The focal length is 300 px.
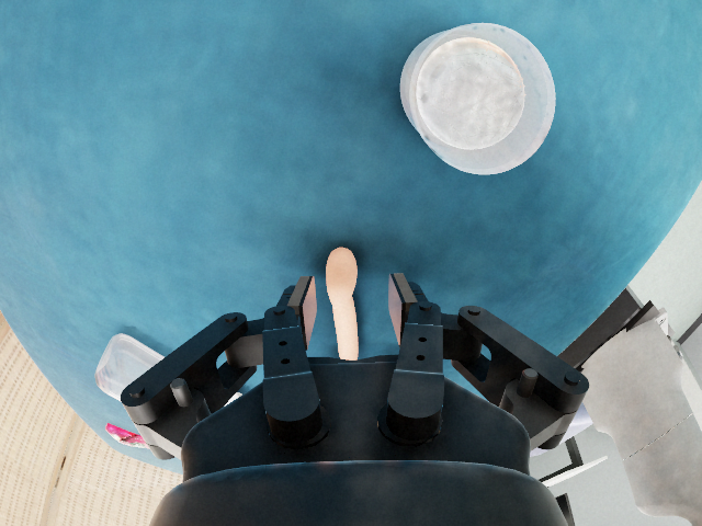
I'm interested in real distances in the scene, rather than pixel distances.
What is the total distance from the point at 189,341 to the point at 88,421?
77.1 centimetres

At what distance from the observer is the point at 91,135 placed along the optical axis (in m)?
0.120

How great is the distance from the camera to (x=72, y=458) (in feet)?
1.804

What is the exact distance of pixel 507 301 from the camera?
21.1cm

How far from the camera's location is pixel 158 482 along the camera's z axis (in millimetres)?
677

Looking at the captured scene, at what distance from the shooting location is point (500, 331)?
94mm

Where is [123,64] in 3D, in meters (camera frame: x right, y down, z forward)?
(-0.115, -0.101, 0.099)

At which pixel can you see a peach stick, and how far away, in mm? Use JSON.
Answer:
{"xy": [337, 285], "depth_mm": 172}

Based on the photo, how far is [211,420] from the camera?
0.062 m

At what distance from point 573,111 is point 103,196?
283mm

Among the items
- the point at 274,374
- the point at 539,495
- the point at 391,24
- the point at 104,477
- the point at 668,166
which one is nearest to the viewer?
the point at 539,495

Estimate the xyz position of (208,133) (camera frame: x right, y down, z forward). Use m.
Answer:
(-0.070, -0.064, 0.130)

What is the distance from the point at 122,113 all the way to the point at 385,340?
0.236 metres

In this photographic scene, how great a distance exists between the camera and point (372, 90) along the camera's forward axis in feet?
0.400

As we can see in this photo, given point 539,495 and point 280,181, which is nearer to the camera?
point 539,495

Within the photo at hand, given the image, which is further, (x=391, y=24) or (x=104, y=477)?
(x=104, y=477)

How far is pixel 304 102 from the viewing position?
0.408 ft

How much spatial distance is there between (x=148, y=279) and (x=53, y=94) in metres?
0.148
